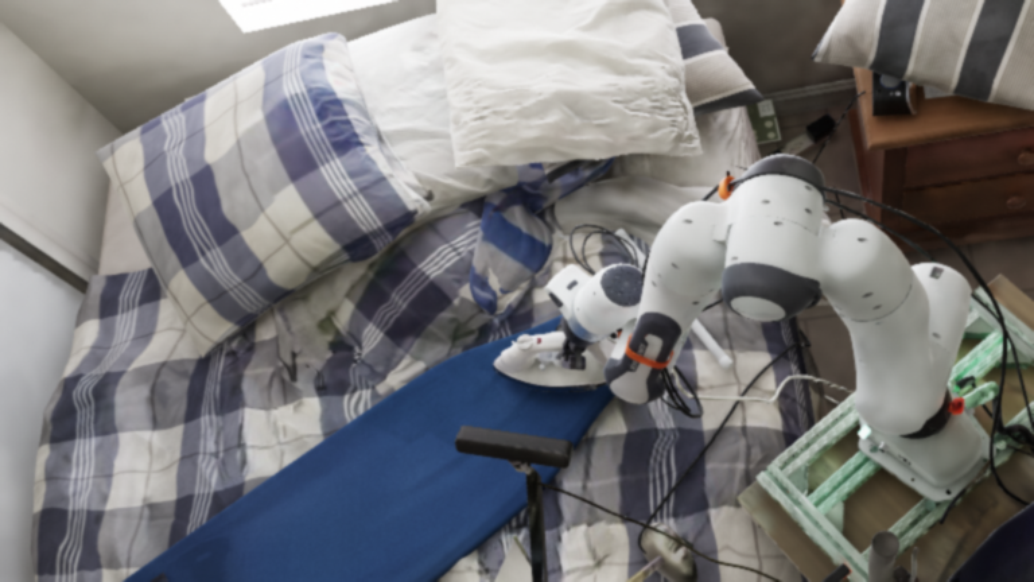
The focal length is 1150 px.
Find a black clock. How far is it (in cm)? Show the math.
Position in the image: (904, 97)
Edge pixels: (872, 93), (915, 93)
Apparent size = 915 - 872 = 43 px
Real size ≈ 8.7 cm
Depth = focal length * real size / apparent size = 1150 * 8.7 / 43 = 232.7 cm
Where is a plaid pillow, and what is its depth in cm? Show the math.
Position in the image: (256, 193)
Edge pixels: (146, 255), (375, 129)
Apparent size = sqrt((375 - 146)^2 + (255 - 129)^2) = 261 px
Real size ≈ 54.2 cm
Depth = focal length * real size / apparent size = 1150 * 54.2 / 261 = 238.8 cm
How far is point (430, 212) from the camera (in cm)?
228.3
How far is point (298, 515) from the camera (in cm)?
219.2
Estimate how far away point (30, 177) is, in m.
2.647
